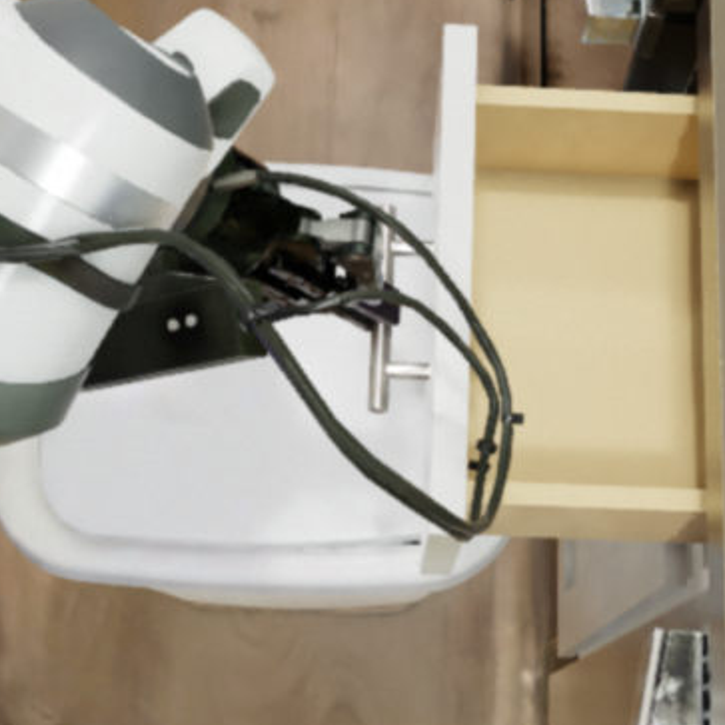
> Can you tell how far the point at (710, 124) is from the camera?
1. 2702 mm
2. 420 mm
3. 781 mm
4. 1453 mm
3. 781 mm
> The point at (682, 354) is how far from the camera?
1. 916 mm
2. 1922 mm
1. 916 mm
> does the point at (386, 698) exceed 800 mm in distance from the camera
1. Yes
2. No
1. Yes
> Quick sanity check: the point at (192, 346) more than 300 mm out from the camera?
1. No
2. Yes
2. Yes
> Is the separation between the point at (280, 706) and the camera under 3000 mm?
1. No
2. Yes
2. Yes
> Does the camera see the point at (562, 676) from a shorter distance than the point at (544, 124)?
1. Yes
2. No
2. No
